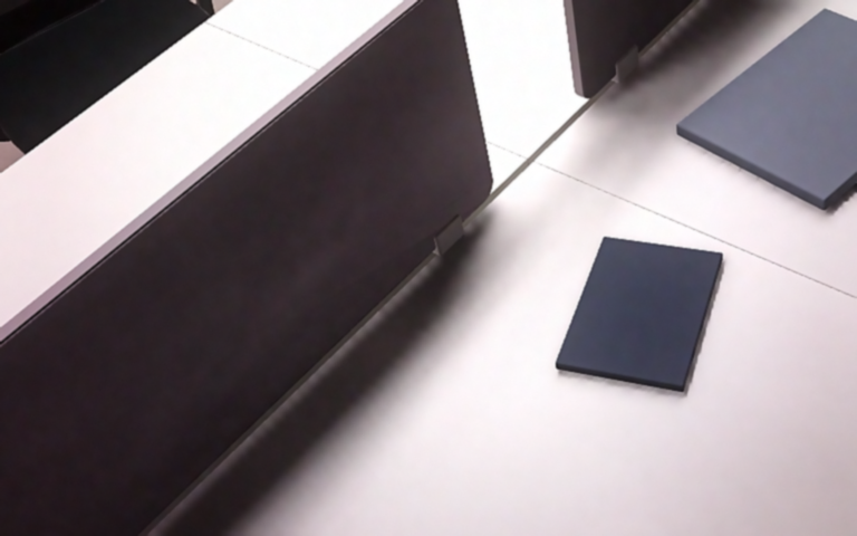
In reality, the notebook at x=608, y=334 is 0.15 m wide.
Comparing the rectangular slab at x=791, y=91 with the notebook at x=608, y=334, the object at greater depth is the rectangular slab.
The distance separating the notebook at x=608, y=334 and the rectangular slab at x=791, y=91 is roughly 0.48 m.
